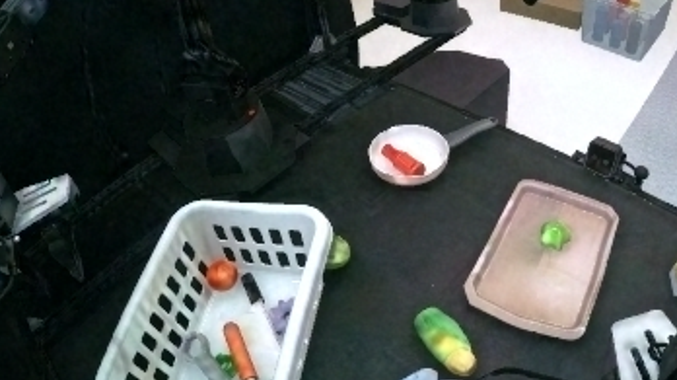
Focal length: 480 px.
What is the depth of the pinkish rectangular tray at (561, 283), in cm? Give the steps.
Actual size ≈ 15.0 cm
Edges: (488, 239), (603, 280)
Size in the image = sqrt((603 - 488)^2 + (280 - 239)^2) = 122 px
Depth = focal length * actual size / size in the image = 480 * 15.0 / 122 = 59.0 cm
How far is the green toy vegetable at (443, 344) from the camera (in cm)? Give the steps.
Actual size ≈ 4.0 cm
Edges: (433, 355), (460, 328)
Size in the image = sqrt((460 - 433)^2 + (355 - 328)^2) = 38 px
Depth = focal length * actual size / size in the image = 480 * 4.0 / 38 = 50.5 cm
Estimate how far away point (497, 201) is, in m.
0.653
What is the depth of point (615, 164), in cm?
64.6
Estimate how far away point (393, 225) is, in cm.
63.7
